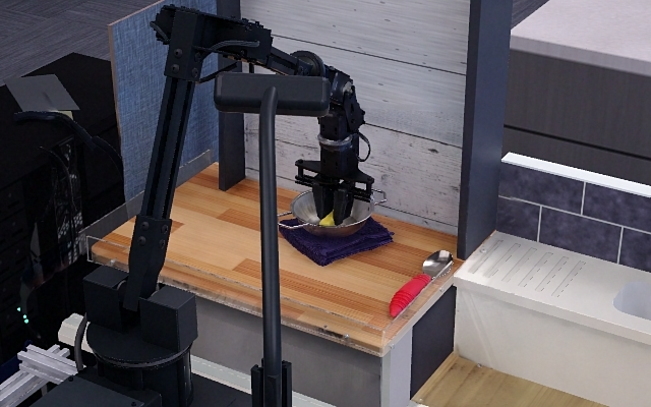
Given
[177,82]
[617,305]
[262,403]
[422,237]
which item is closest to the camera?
[262,403]

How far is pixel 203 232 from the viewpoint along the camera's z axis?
1.501 meters

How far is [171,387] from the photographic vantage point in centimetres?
115.9

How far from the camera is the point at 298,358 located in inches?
54.58

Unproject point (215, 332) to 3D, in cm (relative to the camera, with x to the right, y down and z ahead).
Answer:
(-12.8, 14.9, 143.9)

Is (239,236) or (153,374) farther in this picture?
(239,236)

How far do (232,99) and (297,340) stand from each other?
0.482 meters

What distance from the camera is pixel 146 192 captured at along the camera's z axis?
1133 millimetres

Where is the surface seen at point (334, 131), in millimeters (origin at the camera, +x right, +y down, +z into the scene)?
(10, -81, 1403)

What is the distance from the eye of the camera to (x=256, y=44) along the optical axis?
3.662 feet

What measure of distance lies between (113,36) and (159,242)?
0.403 metres

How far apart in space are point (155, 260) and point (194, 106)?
52.8 cm

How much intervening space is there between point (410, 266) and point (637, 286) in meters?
0.256

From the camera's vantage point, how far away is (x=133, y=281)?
44.79 inches

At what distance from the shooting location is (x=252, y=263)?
4.717ft

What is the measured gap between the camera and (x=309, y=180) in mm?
1461

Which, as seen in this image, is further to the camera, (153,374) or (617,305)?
(617,305)

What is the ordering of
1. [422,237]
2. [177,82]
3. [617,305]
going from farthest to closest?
[422,237], [617,305], [177,82]

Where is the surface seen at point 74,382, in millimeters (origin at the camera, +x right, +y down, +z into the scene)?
(-231, 165, 1149)

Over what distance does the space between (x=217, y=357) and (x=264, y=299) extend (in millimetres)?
650

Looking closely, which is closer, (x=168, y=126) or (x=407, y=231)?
(x=168, y=126)

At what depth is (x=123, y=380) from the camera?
114.5cm

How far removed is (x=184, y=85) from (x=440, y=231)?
1.601ft
